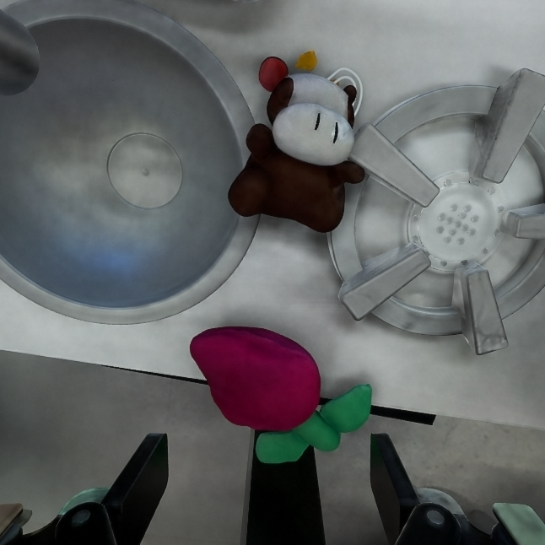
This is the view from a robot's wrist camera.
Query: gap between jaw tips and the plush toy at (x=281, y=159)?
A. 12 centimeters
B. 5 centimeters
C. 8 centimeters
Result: A. 12 centimeters
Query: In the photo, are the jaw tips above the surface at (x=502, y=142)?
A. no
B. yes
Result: A. no
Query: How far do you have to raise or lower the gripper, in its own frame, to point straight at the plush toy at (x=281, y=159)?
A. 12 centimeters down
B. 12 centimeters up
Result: B. 12 centimeters up
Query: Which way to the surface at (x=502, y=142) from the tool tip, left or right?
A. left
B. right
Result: B. right
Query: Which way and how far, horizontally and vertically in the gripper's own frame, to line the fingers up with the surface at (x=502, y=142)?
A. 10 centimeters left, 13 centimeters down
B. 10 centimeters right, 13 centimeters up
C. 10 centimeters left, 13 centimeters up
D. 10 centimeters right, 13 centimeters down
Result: B. 10 centimeters right, 13 centimeters up
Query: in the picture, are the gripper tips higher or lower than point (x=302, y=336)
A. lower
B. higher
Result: A. lower
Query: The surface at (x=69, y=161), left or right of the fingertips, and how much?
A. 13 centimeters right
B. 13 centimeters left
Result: B. 13 centimeters left
